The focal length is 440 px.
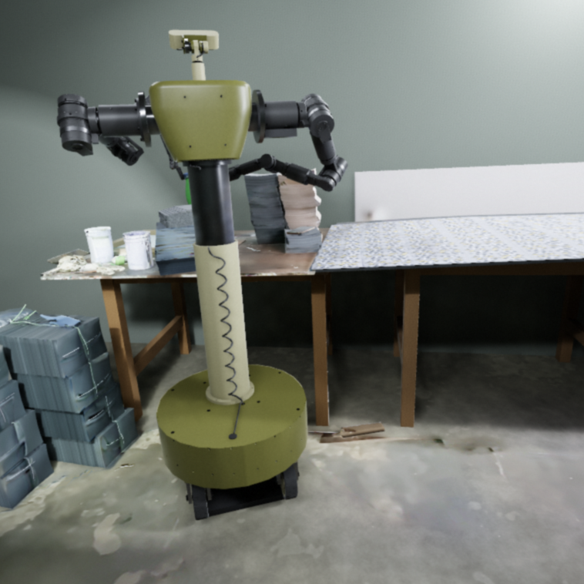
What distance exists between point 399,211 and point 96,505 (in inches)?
82.31

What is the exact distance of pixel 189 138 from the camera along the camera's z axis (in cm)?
134.6

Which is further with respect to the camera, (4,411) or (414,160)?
(414,160)

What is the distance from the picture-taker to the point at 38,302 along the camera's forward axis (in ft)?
10.504

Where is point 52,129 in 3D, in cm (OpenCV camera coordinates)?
(-153.2, -103.5, 277.8)

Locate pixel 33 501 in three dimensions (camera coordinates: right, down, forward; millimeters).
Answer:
(-1016, 822, 1705)

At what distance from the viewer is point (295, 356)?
2.816 metres

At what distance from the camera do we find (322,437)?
2001 millimetres

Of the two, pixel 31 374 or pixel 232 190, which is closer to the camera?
pixel 31 374

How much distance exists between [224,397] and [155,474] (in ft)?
1.663

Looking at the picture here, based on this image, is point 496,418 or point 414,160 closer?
point 496,418

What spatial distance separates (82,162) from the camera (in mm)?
2809

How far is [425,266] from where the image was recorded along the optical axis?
1576 millimetres

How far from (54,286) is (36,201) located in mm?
607

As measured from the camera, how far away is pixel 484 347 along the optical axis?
2723 millimetres

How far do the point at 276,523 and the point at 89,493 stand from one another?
2.544 ft

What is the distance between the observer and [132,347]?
3.069m

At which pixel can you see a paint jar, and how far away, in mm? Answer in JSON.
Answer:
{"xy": [140, 254], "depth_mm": 1832}
